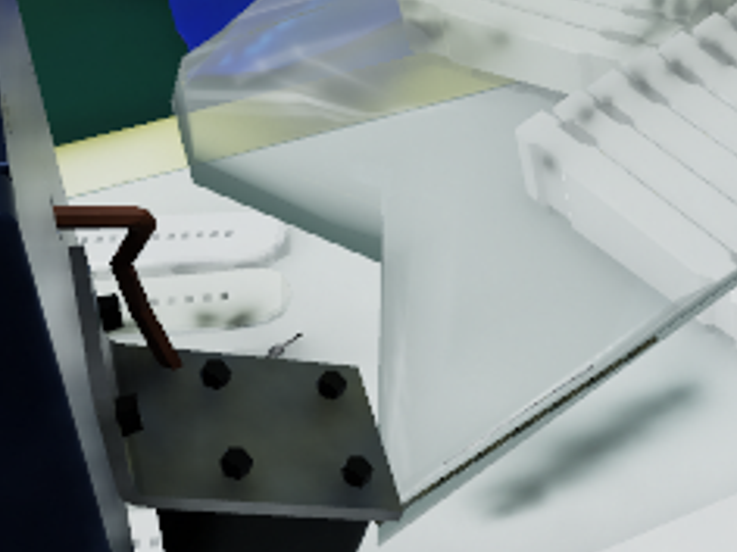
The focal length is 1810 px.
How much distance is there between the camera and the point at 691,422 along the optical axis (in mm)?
443

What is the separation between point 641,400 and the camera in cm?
45.2

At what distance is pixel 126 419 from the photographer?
0.211 metres

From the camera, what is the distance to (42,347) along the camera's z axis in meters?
0.161

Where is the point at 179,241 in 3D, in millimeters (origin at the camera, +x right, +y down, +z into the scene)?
(-54, -10, 532)

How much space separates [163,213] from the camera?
551 millimetres

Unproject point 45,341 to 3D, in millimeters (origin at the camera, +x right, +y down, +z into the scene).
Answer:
(-28, 6, 161)

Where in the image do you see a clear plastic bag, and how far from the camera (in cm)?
(657, 32), 49.2 cm

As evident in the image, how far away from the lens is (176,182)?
0.562m

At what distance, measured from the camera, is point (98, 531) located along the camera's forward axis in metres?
0.178

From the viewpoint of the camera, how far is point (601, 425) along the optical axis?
1.471ft
